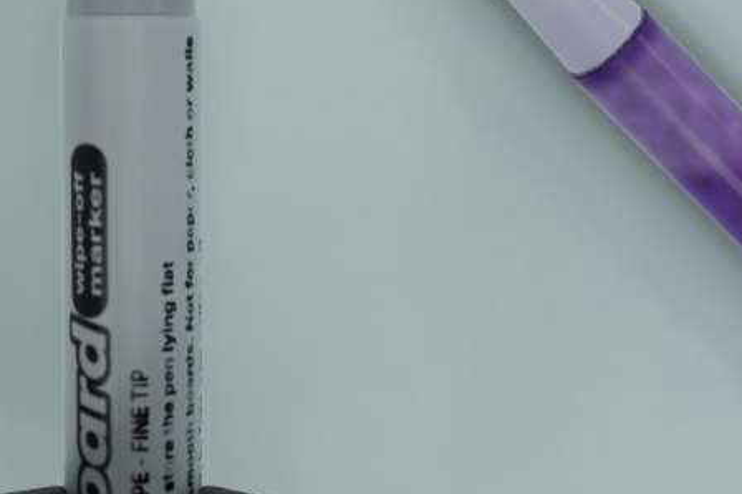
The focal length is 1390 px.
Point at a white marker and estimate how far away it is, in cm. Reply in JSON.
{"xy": [156, 438], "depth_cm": 15.6}
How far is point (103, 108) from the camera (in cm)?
15.3
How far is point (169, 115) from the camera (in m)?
0.154
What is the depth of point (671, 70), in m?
0.215
